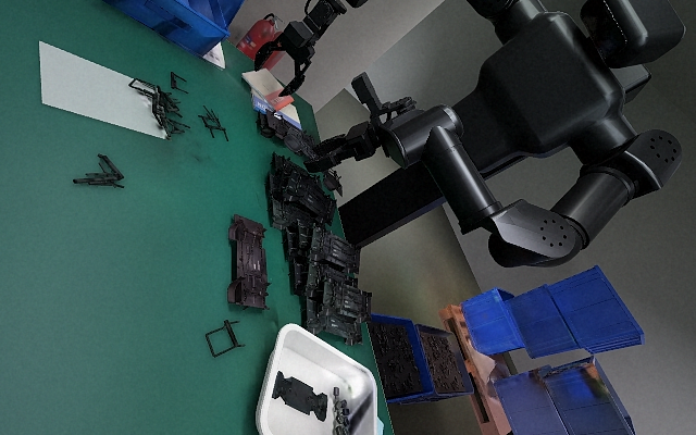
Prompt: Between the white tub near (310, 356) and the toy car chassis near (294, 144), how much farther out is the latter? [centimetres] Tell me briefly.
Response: It's 10.0 cm farther away.

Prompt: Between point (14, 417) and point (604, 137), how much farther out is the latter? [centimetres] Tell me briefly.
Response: It's 30.8 cm farther away.

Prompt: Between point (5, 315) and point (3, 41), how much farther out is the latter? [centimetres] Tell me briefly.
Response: It's 13.5 cm farther away.

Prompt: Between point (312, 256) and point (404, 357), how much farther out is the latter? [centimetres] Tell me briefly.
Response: It's 111.2 cm farther away.

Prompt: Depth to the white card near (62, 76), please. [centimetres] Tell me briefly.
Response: Approximately 51.9 cm.

